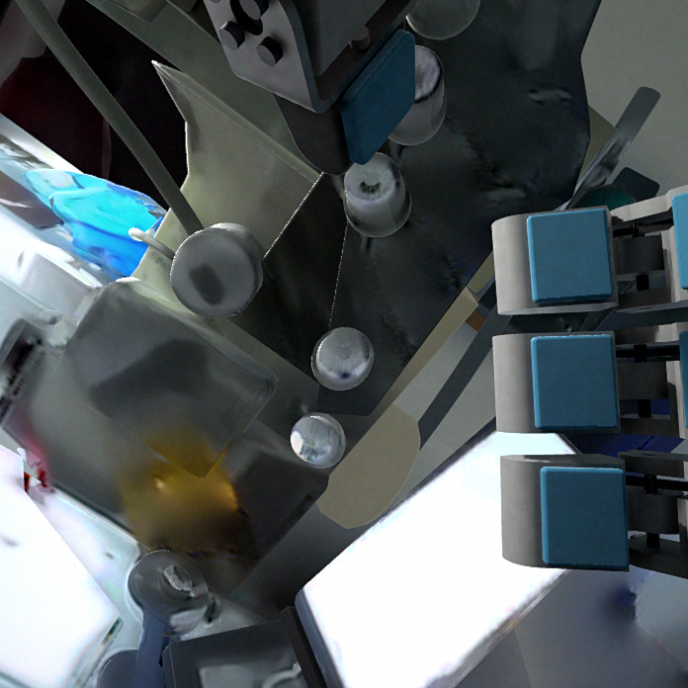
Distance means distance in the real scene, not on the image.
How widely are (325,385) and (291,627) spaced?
122 millimetres

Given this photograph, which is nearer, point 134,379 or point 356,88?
point 356,88

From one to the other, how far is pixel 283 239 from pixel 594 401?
0.155 meters

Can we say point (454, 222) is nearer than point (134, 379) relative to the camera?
Yes

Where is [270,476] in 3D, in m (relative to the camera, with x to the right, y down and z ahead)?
(-0.038, 0.069, 0.264)

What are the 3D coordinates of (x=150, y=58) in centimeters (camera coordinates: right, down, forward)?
(-20.5, -30.2, 53.5)

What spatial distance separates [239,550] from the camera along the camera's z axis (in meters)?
0.281

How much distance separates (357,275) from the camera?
229 mm

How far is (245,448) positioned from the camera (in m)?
0.260

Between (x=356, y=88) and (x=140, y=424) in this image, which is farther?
(x=140, y=424)

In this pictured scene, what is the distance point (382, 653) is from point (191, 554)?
0.117m

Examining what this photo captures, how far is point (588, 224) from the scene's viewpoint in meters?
0.124

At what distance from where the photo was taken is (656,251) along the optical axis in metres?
0.127

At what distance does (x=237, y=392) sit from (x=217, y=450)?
0.116 ft

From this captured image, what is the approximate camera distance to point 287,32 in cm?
7.5

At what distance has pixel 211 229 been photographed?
22.2 cm

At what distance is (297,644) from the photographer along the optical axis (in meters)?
0.243
